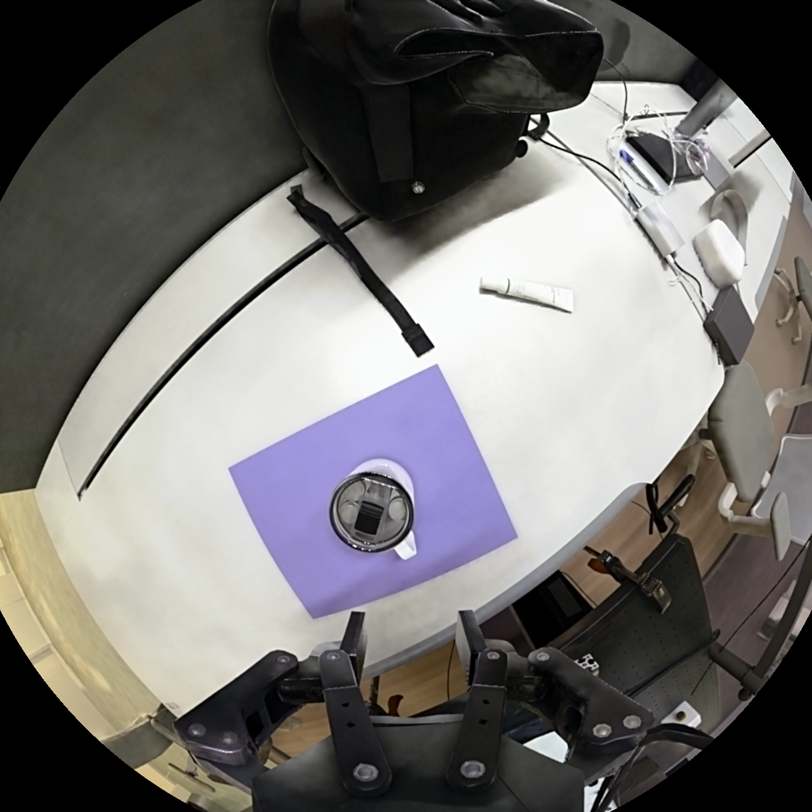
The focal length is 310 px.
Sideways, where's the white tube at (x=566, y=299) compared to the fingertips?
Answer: Right 22.7 cm.
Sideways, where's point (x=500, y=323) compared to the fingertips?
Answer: Right 12.4 cm.
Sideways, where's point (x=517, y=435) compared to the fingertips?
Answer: Right 14.3 cm.
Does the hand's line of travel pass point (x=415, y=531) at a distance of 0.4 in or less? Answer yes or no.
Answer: No.
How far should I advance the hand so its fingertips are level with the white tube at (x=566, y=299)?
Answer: 22.7 cm.
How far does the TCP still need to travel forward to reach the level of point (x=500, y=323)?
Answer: 24.0 cm.
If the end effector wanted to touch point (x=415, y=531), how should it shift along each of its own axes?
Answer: Right 0.9 cm, down 2.4 cm, forward 25.7 cm.
